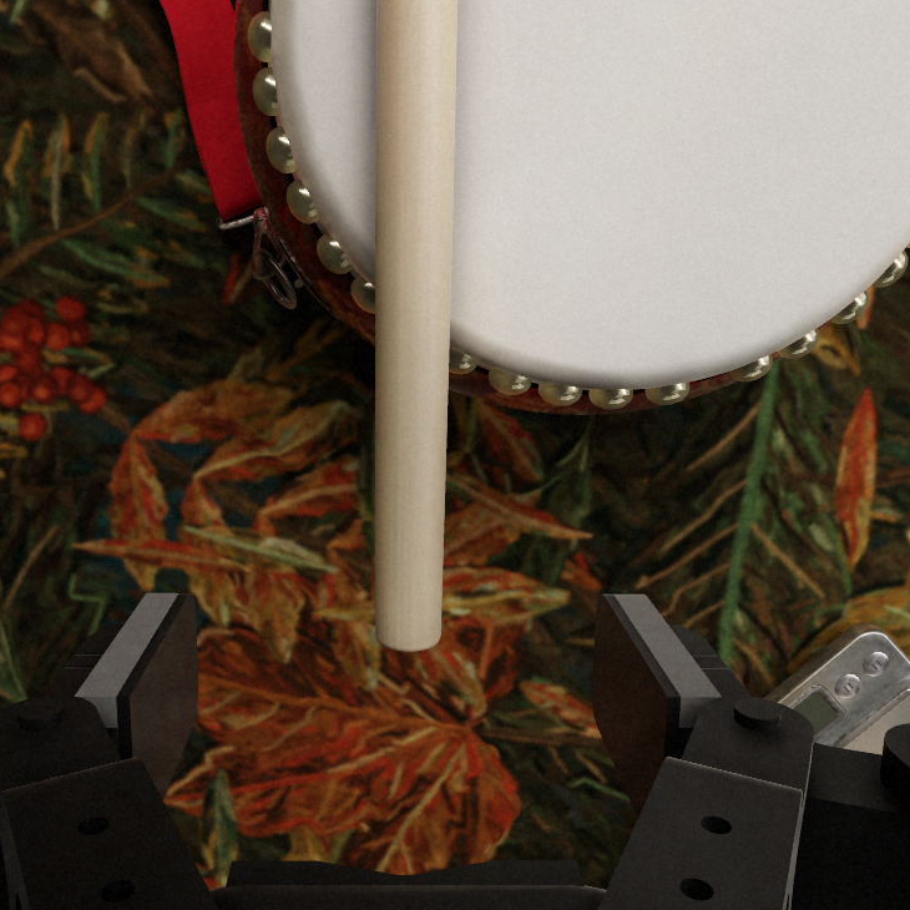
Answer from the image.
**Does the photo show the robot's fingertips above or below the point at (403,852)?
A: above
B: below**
A: above

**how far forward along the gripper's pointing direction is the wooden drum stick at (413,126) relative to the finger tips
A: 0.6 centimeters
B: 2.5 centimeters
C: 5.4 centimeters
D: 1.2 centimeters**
C: 5.4 centimeters

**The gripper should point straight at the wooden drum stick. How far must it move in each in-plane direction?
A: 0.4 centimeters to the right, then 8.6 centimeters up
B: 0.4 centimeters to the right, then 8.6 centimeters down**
A: 0.4 centimeters to the right, then 8.6 centimeters up

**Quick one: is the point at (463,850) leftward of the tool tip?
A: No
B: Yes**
A: No

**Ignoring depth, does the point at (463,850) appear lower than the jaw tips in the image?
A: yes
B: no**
A: yes

